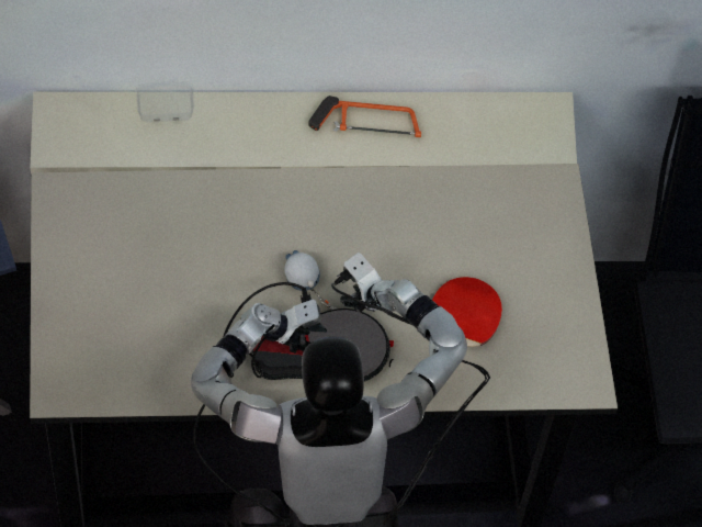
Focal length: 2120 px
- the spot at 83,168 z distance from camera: 15 feet
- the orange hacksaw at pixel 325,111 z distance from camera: 15 feet
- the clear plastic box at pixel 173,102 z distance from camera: 15 feet
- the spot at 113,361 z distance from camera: 14 feet
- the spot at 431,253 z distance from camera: 15 feet
